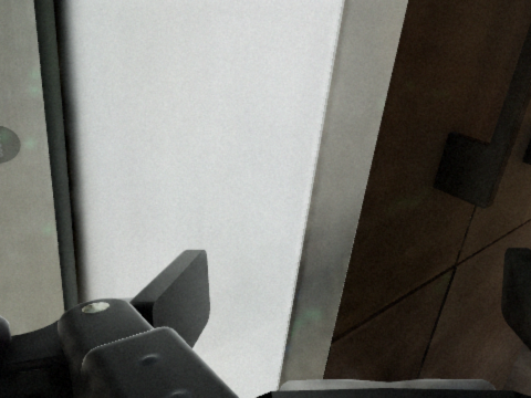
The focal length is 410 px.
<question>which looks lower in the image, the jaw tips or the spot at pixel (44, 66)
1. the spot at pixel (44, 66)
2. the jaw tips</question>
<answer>2</answer>
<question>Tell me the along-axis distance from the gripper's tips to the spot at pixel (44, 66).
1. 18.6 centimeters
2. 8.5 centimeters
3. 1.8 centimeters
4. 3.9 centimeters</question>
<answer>1</answer>
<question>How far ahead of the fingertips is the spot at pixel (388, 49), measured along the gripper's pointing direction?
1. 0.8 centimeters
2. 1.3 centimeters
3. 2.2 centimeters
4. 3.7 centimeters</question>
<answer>4</answer>
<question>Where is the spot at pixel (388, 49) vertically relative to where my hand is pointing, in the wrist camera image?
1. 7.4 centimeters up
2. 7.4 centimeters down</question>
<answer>1</answer>
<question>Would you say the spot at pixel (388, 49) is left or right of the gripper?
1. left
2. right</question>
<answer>2</answer>
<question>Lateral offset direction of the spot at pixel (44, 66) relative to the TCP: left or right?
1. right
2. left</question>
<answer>2</answer>
